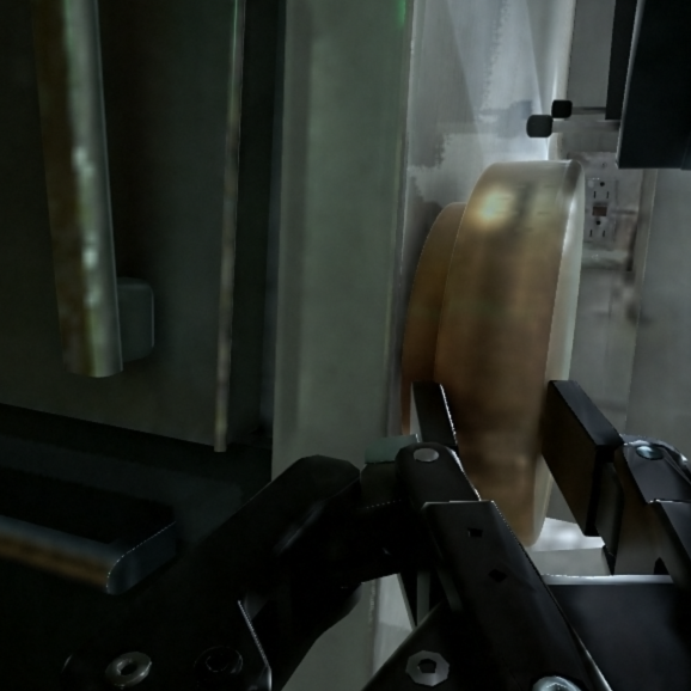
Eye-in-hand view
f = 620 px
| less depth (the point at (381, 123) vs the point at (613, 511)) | The point at (613, 511). |
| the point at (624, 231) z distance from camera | 707 millimetres. |
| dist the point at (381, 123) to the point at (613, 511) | 107 millimetres. |
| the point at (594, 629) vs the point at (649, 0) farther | The point at (649, 0). |
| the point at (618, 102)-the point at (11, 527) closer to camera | The point at (11, 527). |
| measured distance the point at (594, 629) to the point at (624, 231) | 711 millimetres. |
